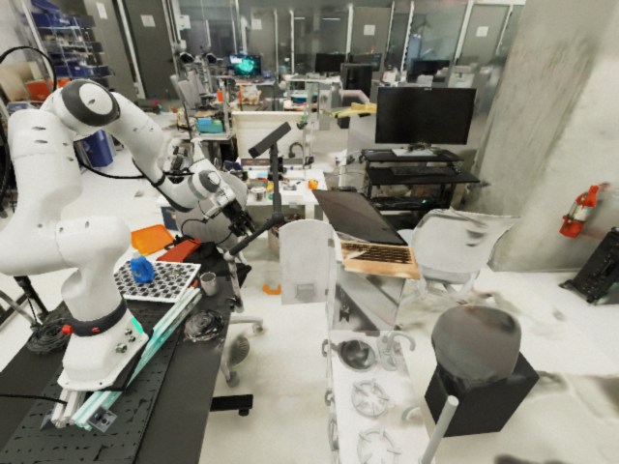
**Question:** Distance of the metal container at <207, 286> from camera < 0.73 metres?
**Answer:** No

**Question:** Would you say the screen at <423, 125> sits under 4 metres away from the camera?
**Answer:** Yes

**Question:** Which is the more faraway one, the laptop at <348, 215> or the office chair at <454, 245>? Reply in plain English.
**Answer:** The office chair is the more distant one.

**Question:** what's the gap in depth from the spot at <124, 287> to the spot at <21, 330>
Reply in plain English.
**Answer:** 0.85 metres more distance.

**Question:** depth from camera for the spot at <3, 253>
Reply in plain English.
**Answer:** It's about 0.61 metres away.

